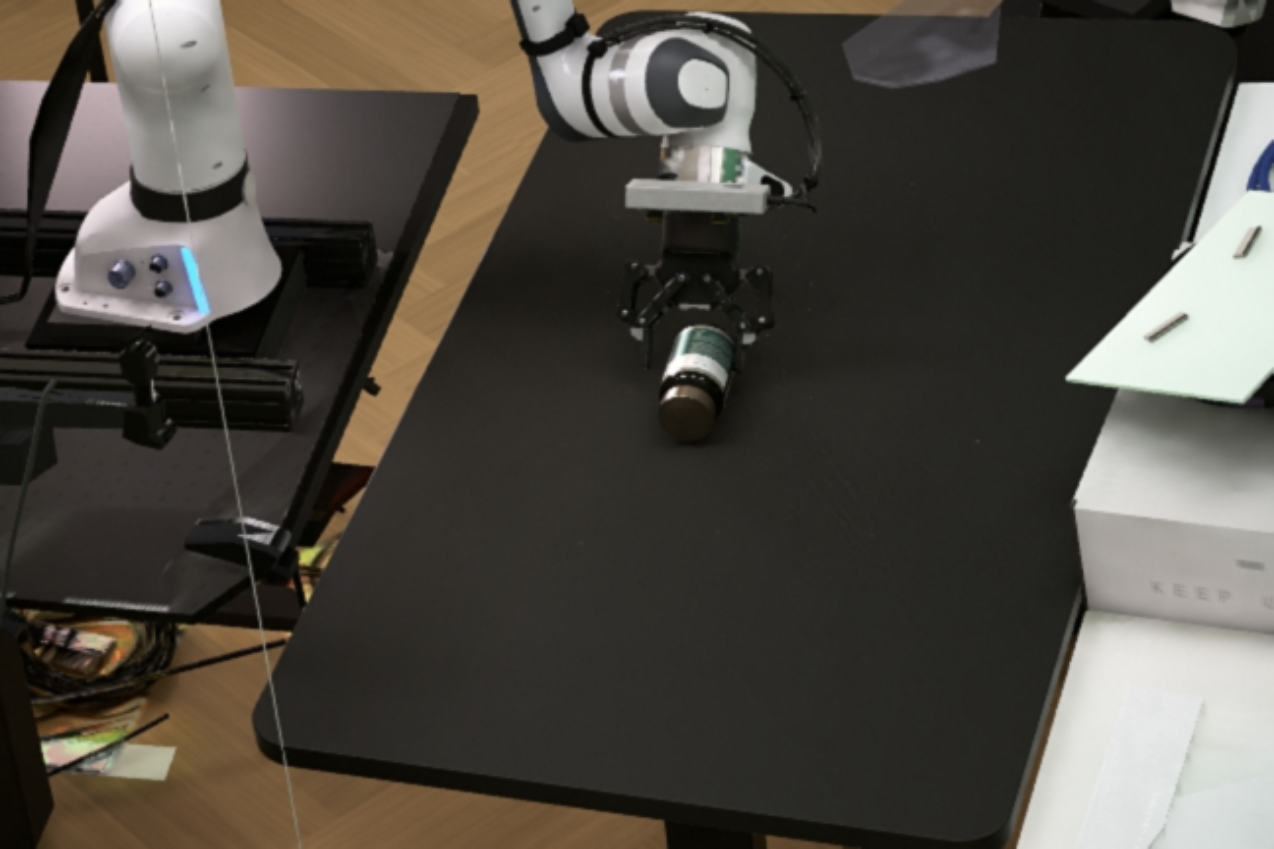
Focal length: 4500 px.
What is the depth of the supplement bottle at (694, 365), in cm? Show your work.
Physical size ≈ 6.1 cm
Edges: (670, 357), (730, 377)
Size in the image = sqrt((730 - 670)^2 + (377 - 357)^2) = 63 px
Depth = focal length * physical size / size in the image = 4500 * 6.1 / 63 = 435.7 cm
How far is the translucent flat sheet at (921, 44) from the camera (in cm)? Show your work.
Physical size ≈ 16.6 cm
Edges: (841, 44), (996, 44)
Size in the image = 996 - 841 = 155 px
Depth = focal length * physical size / size in the image = 4500 * 16.6 / 155 = 481.9 cm
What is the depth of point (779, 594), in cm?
411.5
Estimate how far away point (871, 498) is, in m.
4.214
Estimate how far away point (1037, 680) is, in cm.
398.0
